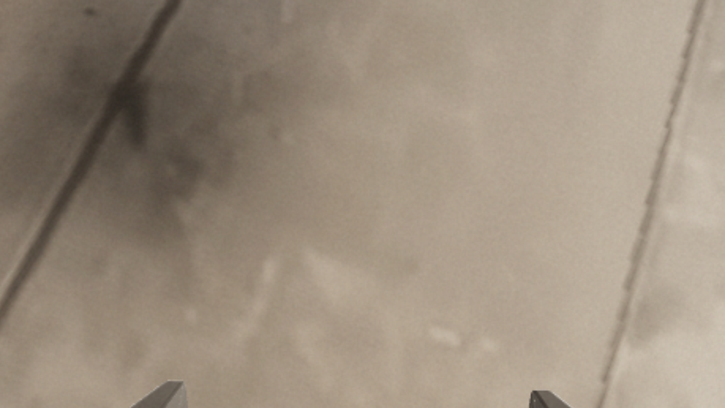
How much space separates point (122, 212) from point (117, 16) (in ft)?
0.246

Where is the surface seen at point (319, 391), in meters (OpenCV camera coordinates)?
(-0.013, 0.057, 0.222)

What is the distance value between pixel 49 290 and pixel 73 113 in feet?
0.202

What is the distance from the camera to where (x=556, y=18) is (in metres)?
0.271

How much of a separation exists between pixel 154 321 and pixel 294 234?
51 mm

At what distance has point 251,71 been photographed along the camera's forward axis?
0.259 m

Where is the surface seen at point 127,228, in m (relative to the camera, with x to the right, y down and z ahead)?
(-0.076, 0.008, 0.238)

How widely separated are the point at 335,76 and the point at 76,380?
0.130 metres

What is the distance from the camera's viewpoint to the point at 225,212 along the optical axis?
9.47 inches

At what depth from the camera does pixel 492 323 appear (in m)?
0.231

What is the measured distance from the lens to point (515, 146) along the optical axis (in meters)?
0.252

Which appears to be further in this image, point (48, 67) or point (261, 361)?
point (48, 67)

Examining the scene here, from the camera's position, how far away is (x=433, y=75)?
261 millimetres

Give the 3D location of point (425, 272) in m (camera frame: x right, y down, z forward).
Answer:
(0.020, 0.022, 0.236)

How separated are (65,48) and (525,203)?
0.168m

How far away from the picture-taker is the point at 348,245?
23.8cm

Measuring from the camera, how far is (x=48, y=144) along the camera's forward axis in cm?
24.7

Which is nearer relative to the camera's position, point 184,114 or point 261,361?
point 261,361

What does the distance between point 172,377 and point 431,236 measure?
9.2 cm

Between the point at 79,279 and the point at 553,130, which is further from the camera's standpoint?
the point at 553,130

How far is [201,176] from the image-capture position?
24.5cm
